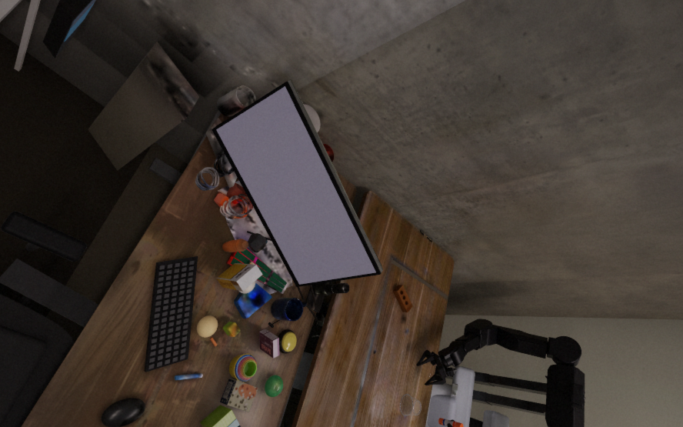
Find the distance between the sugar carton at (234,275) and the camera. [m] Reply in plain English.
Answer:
Looking through the camera, the sugar carton at (234,275) is about 1.33 m away.
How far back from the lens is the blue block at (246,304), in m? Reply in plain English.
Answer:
The distance between the lens and the blue block at (246,304) is 1.42 m.
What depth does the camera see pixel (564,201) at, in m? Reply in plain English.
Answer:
Relative to the camera, pixel (564,201) sits at a depth of 1.61 m.
